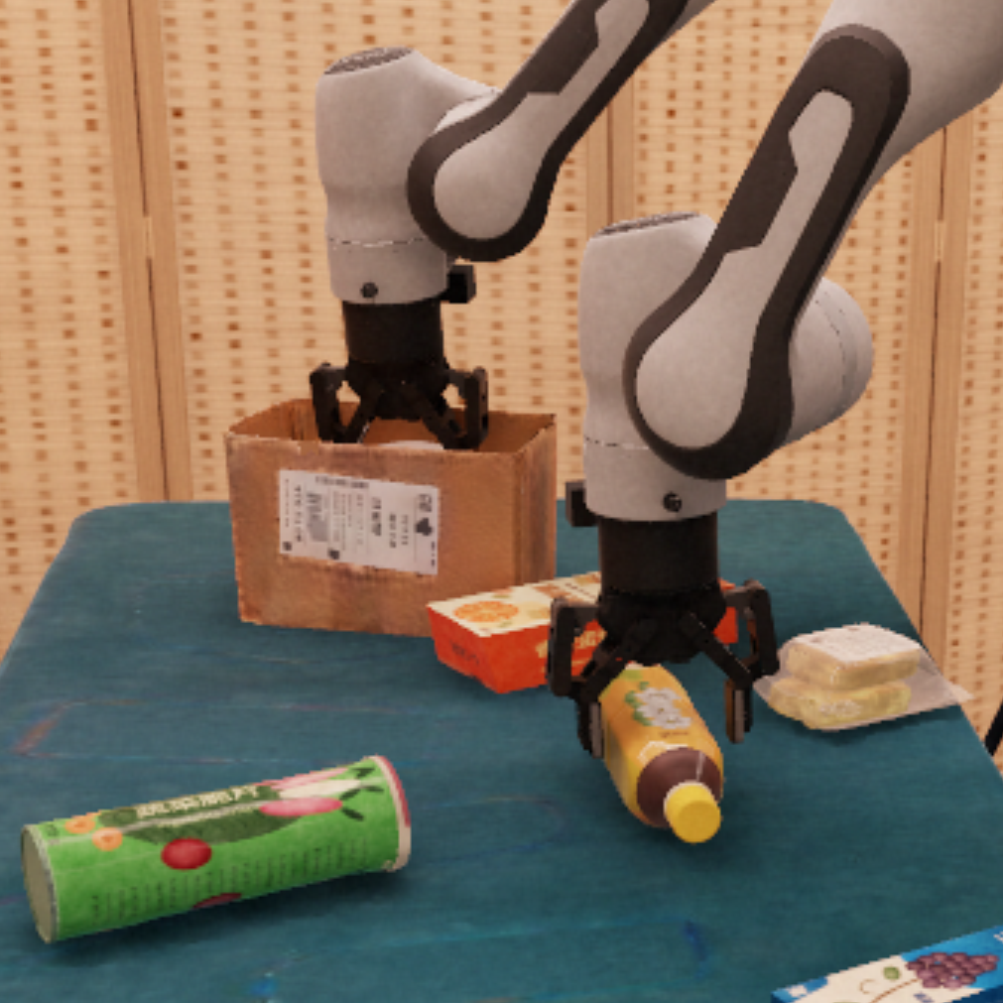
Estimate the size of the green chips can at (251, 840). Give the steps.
Actual size ≈ 20.6 cm
Opposite edges: (25, 886), (395, 812)
Apparent size = √((395 − 25)² + (886 − 812)²) = 377 px
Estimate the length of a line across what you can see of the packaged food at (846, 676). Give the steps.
Actual size ≈ 12.6 cm
Opposite edges: (759, 694), (931, 660)
Apparent size = √((931 − 759)² + (694 − 660)²) = 175 px
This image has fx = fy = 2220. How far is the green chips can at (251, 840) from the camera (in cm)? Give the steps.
Depth = focal length × actual size / apparent size = 2220 × 20.6 / 377 = 121.3 cm
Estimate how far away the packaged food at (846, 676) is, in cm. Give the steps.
Depth = focal length × actual size / apparent size = 2220 × 12.6 / 175 = 159.8 cm
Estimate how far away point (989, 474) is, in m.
2.66
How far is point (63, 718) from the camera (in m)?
1.54
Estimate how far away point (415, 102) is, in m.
1.61
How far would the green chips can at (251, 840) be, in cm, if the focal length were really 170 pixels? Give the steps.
Depth = focal length × actual size / apparent size = 170 × 20.6 / 377 = 9.3 cm
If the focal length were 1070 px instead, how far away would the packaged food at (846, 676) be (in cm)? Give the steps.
Depth = focal length × actual size / apparent size = 1070 × 12.6 / 175 = 77.0 cm
